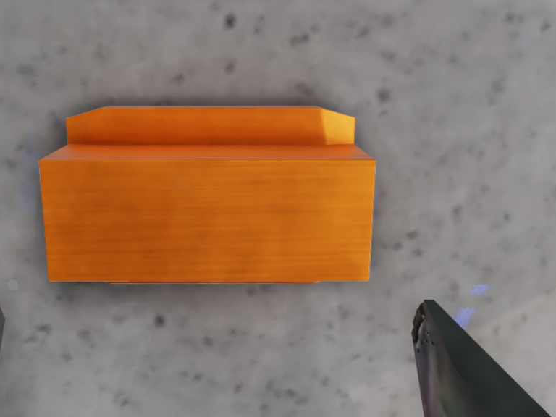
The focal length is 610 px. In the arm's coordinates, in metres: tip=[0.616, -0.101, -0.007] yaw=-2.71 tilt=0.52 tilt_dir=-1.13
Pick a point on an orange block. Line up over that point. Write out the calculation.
Orange block: at (248, 219)
Spot straight below the gripper: (212, 260)
Offset right in the image ~ 0.006 m
Offset up in the image ~ 0.014 m
Image right, in the arm's axes = (cos(yaw), sin(yaw)) = (cos(-2.71), sin(-2.71)) = (-0.908, -0.418)
Image up, in the arm's axes = (-sin(yaw), cos(yaw)) = (0.418, -0.908)
Move = offset right * image right + offset up * image up = 0.006 * (-0.908, -0.418) + 0.014 * (0.418, -0.908) = (0.000, -0.015) m
New position = tip + move = (0.616, -0.101) + (0.000, -0.015) = (0.616, -0.116) m
Length of the move = sqrt(0.000**2 + (-0.015)**2) = 0.015 m
Lined up before the move (within 0.02 m)? 0.015 < 0.02, so yes
